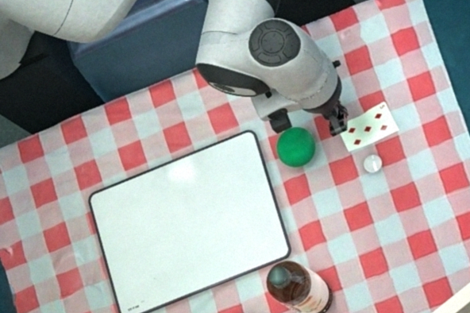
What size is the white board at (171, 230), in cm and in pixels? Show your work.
True size ≈ 30.3 cm
Opposite edges: (103, 258), (273, 191)
Size in pixels = √((273 − 103)² + (258 − 191)²) = 183 px
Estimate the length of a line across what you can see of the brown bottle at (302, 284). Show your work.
True size ≈ 6.5 cm
Opposite edges: (288, 307), (311, 270)
Size in pixels = √((311 − 288)² + (307 − 270)²) = 44 px
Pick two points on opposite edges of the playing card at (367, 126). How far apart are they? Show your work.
True size ≈ 8.6 cm
Opposite edges: (343, 139), (391, 115)
Size in pixels = √((391 − 343)² + (139 − 115)²) = 54 px
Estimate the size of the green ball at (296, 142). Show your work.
True size ≈ 6.4 cm
Opposite edges: (296, 127), (296, 167)
Size in pixels = 167 − 127 = 40 px
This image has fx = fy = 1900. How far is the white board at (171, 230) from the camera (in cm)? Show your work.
Distance from the camera = focal length × true size / size in pixels = 1900 × 30.3 / 183 = 314.6 cm
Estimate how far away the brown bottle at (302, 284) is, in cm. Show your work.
Distance from the camera = focal length × true size / size in pixels = 1900 × 6.5 / 44 = 280.7 cm
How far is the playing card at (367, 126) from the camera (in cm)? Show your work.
Distance from the camera = focal length × true size / size in pixels = 1900 × 8.6 / 54 = 302.6 cm
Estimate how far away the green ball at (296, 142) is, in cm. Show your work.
Distance from the camera = focal length × true size / size in pixels = 1900 × 6.4 / 40 = 304.0 cm
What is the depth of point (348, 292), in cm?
294.2
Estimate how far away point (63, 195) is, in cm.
313.3
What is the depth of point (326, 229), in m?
2.981
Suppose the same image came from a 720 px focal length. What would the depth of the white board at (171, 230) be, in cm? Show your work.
Distance from the camera = focal length × true size / size in pixels = 720 × 30.3 / 183 = 119.2 cm
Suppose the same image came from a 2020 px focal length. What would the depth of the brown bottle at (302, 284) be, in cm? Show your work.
Distance from the camera = focal length × true size / size in pixels = 2020 × 6.5 / 44 = 298.4 cm
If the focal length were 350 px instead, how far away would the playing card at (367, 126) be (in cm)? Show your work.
Distance from the camera = focal length × true size / size in pixels = 350 × 8.6 / 54 = 55.7 cm
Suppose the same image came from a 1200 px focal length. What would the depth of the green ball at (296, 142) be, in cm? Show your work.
Distance from the camera = focal length × true size / size in pixels = 1200 × 6.4 / 40 = 192.0 cm
